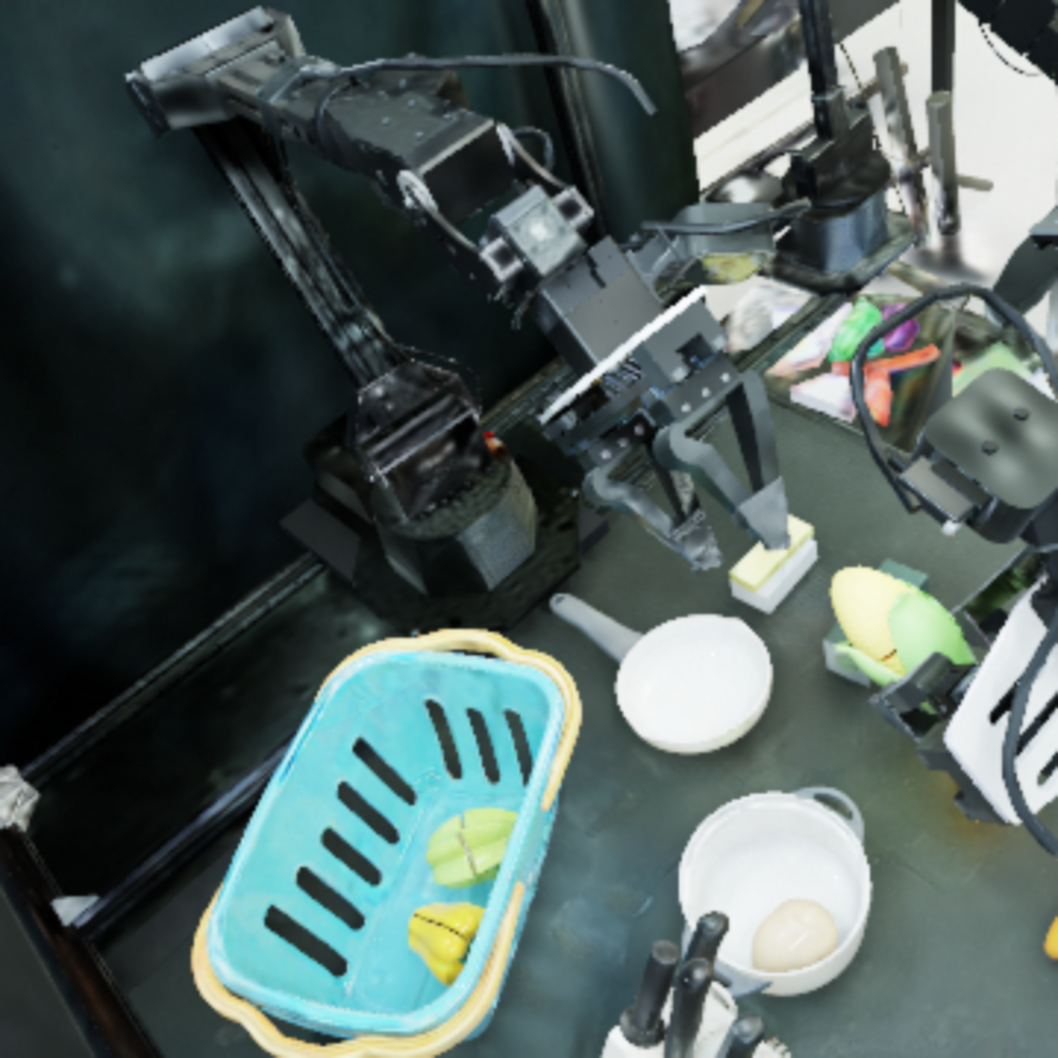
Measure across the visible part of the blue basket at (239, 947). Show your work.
True span ≈ 18.9 cm
Opposite edges: (258, 802), (534, 894)
Span in pixels = sqrt((534 - 258)^2 + (894 - 802)^2) = 291 px
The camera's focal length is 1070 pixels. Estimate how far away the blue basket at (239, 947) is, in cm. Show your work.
Depth = focal length * true span / span in pixels = 1070 * 18.9 / 291 = 69.5 cm
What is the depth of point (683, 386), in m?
0.453
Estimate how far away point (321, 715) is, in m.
0.725
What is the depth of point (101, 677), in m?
0.949
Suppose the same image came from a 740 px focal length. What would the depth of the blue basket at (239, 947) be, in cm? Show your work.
Depth = focal length * true span / span in pixels = 740 * 18.9 / 291 = 48.1 cm
